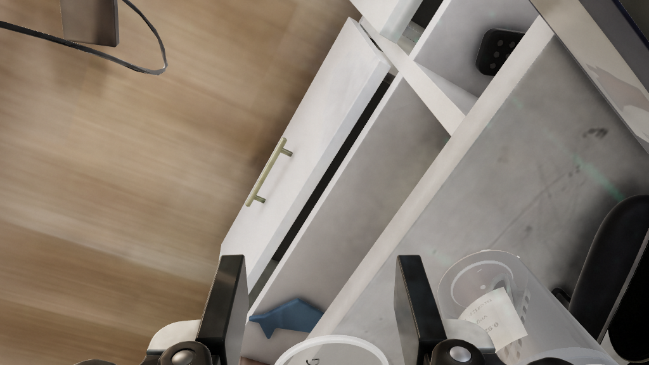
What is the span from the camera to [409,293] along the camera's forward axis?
130mm

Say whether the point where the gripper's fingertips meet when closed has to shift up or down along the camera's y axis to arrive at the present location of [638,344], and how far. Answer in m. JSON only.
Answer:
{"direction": "down", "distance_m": 0.117}

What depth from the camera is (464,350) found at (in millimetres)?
108

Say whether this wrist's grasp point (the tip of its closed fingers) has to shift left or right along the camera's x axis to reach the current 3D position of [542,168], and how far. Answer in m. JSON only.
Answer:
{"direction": "right", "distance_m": 0.174}

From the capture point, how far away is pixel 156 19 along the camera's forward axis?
86.6 centimetres

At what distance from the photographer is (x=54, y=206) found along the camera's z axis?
3.384 ft

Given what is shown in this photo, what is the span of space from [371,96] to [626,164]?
0.282 meters

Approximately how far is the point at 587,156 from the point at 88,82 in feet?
2.834

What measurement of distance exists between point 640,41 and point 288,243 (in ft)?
2.674

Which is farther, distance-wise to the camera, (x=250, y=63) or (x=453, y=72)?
(x=250, y=63)

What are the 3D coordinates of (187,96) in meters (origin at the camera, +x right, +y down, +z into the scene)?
(-0.270, -0.170, 0.941)

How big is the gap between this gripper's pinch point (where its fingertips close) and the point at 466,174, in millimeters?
248

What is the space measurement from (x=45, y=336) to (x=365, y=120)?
991 mm

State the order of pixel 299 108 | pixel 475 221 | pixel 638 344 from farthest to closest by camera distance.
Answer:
pixel 299 108, pixel 638 344, pixel 475 221

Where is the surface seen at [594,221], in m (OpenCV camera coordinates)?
(0.232, 0.033, 0.409)

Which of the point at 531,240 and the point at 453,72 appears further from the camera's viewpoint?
the point at 453,72

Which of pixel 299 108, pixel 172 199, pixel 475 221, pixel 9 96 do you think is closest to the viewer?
pixel 475 221

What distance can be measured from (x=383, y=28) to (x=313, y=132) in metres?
0.193

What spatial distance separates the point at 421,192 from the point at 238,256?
10.87 inches

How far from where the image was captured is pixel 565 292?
17.34 inches

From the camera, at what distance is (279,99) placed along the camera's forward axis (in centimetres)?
96.2

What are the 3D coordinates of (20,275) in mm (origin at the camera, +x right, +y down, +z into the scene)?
(-709, 218, 1111)

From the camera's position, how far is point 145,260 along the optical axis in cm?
112.3

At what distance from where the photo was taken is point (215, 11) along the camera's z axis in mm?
869

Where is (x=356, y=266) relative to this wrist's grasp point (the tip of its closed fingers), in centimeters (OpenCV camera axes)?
(4.6, 8.9, 51.5)

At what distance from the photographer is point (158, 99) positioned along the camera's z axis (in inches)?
36.94

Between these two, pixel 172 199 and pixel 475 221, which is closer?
pixel 475 221
